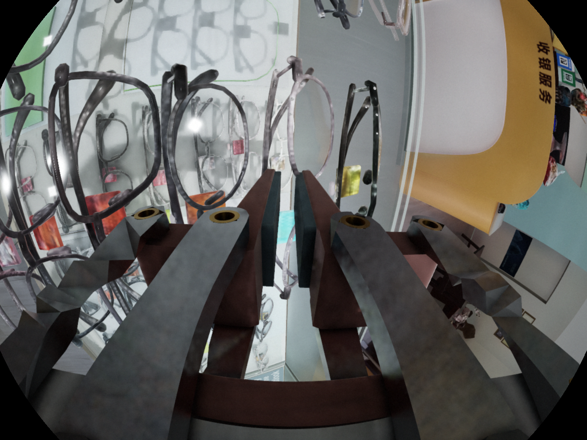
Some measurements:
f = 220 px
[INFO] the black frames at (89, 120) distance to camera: 5.5 cm.
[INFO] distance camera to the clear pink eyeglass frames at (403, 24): 9.4 cm.
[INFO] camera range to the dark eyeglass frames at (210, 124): 8.1 cm.
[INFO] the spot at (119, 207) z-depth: 7.7 cm.
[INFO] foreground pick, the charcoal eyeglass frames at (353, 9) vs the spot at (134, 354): The spot at (134, 354).
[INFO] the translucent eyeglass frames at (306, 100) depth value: 9.0 cm.
